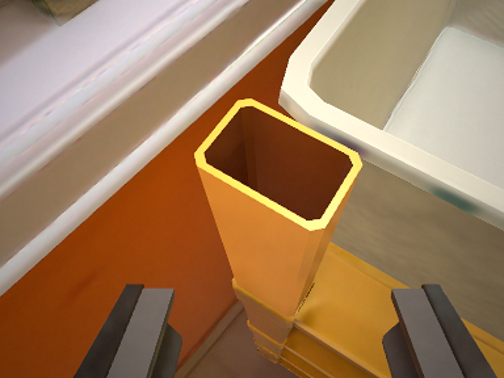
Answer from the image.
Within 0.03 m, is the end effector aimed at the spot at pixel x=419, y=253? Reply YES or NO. NO
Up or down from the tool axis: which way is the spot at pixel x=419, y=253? down
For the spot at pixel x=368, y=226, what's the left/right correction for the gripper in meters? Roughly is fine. right: 0.04 m
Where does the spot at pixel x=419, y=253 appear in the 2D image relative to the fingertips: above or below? above
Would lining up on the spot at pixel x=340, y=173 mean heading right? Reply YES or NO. YES
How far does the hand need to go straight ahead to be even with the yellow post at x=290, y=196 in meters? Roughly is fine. ~0.03 m
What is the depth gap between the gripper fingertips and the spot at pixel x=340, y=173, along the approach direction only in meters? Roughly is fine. ~0.01 m
